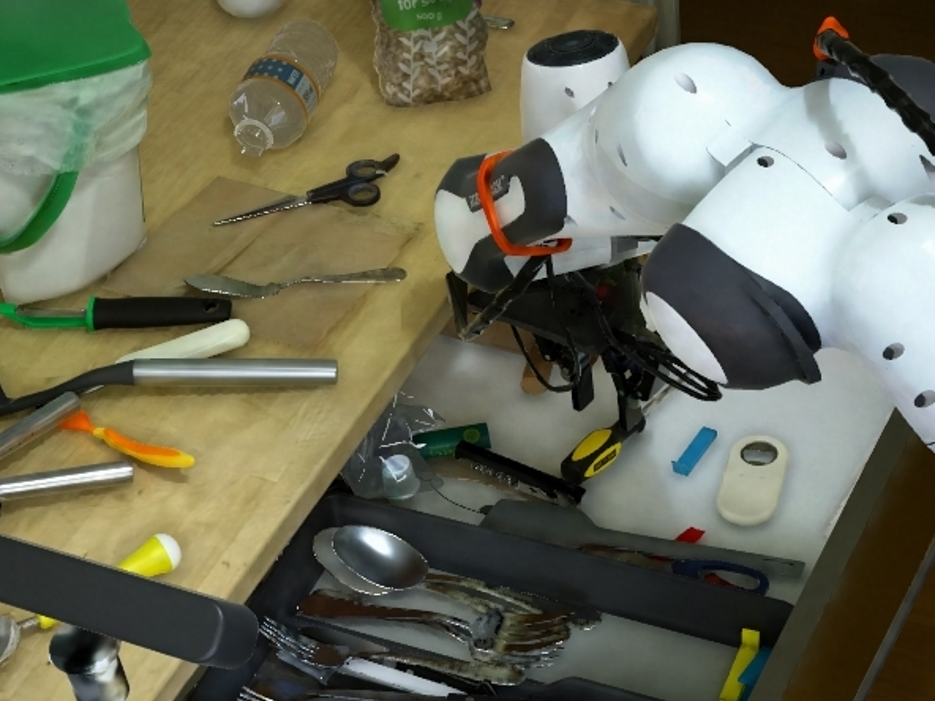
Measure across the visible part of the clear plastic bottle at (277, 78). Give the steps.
Physical span ≈ 7.0 cm
Edges: (251, 63), (318, 104)
Span in pixels = sqrt((318 - 251)^2 + (104 - 63)^2) = 79 px
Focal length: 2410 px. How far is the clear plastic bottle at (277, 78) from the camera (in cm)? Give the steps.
Depth = focal length * physical span / span in pixels = 2410 * 7.0 / 79 = 213.5 cm
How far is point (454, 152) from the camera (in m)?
2.071
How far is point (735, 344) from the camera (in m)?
1.302
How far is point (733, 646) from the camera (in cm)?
184.4
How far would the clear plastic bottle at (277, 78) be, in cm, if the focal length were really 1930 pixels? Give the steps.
Depth = focal length * physical span / span in pixels = 1930 * 7.0 / 79 = 171.0 cm
